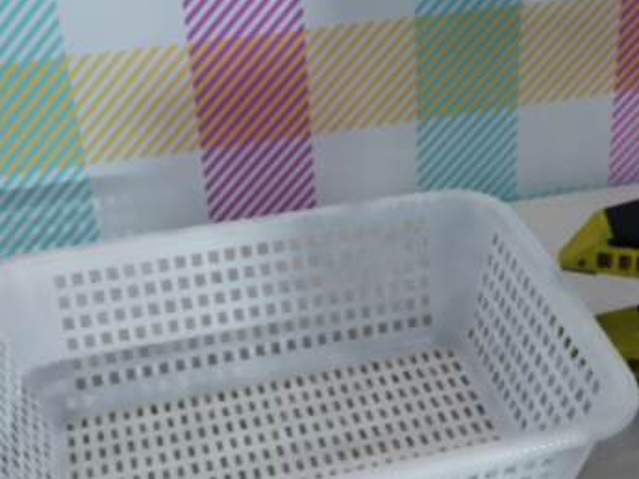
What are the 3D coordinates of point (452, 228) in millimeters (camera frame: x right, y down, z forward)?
(91, -8, 808)

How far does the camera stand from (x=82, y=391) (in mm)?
787

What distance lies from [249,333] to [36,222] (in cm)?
23.7

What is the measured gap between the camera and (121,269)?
77.1 centimetres

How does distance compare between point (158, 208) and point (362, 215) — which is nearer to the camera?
point (362, 215)

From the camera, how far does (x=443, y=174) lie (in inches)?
39.42

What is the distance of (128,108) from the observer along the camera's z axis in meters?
0.914

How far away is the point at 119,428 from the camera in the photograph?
2.533 ft

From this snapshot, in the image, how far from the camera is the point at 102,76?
897 millimetres

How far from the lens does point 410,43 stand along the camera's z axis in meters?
0.936

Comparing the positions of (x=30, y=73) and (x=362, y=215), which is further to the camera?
(x=30, y=73)

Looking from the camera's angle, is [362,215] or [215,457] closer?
[215,457]

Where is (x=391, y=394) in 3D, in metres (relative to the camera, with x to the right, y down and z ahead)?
(0.048, 0.104, 0.784)

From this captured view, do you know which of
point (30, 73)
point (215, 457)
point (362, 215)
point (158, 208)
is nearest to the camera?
point (215, 457)

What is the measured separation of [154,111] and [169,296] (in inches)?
7.63

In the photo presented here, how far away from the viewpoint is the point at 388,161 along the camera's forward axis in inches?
38.72

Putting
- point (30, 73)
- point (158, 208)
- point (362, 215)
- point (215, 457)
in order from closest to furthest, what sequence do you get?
point (215, 457) < point (362, 215) < point (30, 73) < point (158, 208)

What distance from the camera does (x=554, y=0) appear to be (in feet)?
3.096

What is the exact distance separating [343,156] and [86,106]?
20.6cm

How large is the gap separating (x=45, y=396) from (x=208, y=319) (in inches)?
5.80

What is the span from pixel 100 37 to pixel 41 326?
0.760 ft

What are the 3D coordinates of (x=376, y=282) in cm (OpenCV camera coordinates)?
(3.9, 2.9, 80.9)

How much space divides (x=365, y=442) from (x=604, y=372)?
0.579 ft
